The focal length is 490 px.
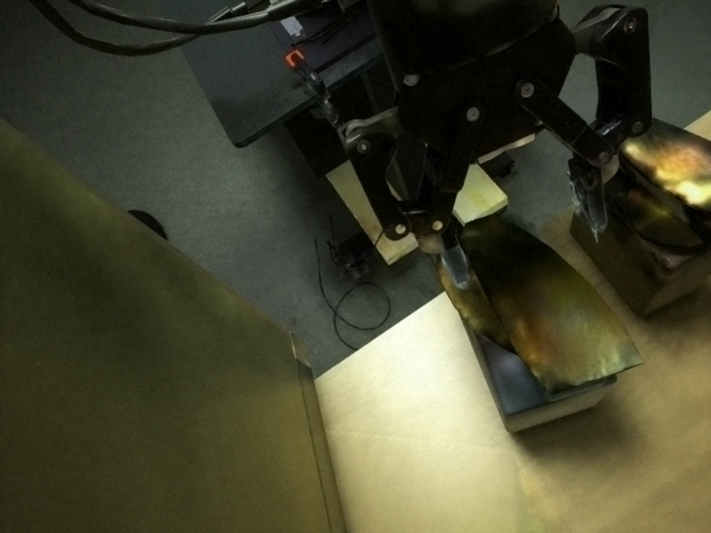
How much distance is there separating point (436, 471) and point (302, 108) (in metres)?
0.649

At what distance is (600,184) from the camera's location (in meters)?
0.252

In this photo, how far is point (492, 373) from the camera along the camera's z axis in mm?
311

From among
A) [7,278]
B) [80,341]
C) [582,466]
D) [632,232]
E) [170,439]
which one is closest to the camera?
[7,278]

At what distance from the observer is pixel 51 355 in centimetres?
17.0

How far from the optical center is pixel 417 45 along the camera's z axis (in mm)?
192

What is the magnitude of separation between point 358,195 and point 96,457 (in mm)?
1331

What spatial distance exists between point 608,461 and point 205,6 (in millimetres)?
1089

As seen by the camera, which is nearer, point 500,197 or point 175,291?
point 175,291

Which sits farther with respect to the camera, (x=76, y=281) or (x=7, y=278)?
(x=76, y=281)

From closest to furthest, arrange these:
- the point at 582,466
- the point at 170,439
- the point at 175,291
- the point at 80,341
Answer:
the point at 80,341 → the point at 170,439 → the point at 175,291 → the point at 582,466

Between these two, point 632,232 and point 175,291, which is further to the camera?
point 632,232

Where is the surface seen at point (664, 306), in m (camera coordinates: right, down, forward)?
(0.246, 0.032, 0.393)

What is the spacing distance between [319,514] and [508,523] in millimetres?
139

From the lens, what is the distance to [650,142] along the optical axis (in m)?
0.313

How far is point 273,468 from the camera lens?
11.97 inches

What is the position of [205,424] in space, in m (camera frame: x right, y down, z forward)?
(-0.076, 0.079, 0.248)

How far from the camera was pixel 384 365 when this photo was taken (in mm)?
437

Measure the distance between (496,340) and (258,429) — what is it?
0.516 feet

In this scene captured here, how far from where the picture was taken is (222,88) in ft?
2.987

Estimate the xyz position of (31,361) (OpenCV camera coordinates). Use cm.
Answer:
(-10.6, 3.1, 16.1)

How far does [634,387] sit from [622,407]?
1.9 centimetres

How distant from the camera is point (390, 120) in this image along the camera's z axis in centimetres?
22.7
